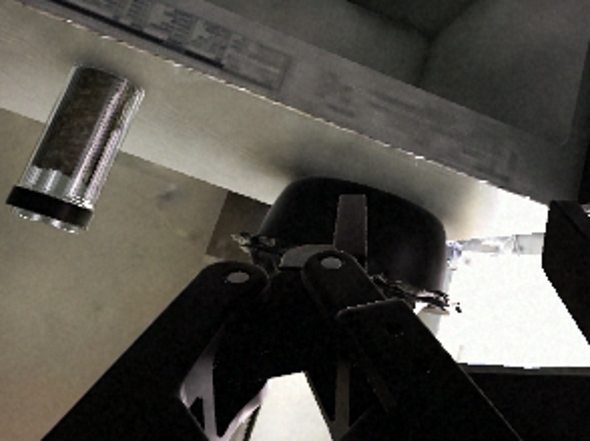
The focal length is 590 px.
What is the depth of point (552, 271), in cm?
15.8
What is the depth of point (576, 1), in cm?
39.4
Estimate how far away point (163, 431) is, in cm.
7.7
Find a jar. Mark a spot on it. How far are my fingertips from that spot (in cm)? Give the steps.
Where the fingertips would meet: at (452, 226), depth ≈ 16.9 cm
Jar: at (105, 113), depth ≈ 33.1 cm
Forward = object depth − fingertip depth = 33.1 − 16.9 = 16.2 cm
Right of the fingertips ≈ -16.4 cm
Down from the fingertips ≈ -4.1 cm
Straight-line distance = √(forward² + right² + down²) = √(16.2² + (-16.4)² + (-4.1)²) = 23.4 cm
